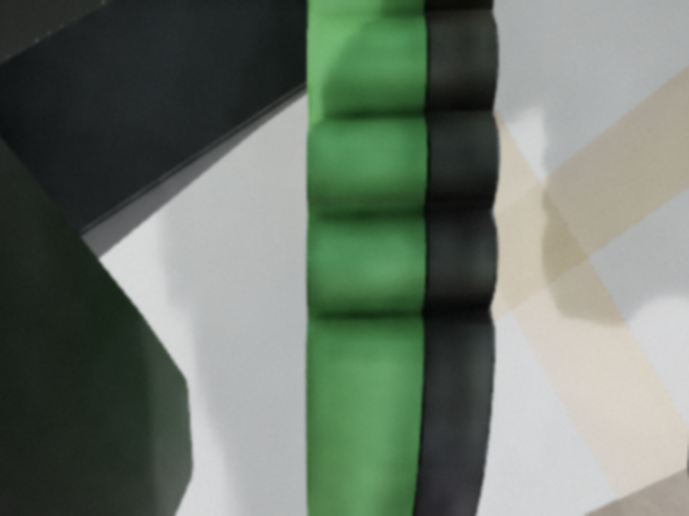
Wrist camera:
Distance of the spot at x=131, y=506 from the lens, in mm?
About 66 mm.
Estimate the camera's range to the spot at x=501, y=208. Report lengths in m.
About 0.210 m.
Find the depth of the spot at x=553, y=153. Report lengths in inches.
About 7.9 in.
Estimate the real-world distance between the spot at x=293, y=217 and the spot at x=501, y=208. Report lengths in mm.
They're about 81 mm apart.
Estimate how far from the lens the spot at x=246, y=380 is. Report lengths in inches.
Approximately 10.8 in.
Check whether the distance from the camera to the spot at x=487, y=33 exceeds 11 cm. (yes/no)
No.
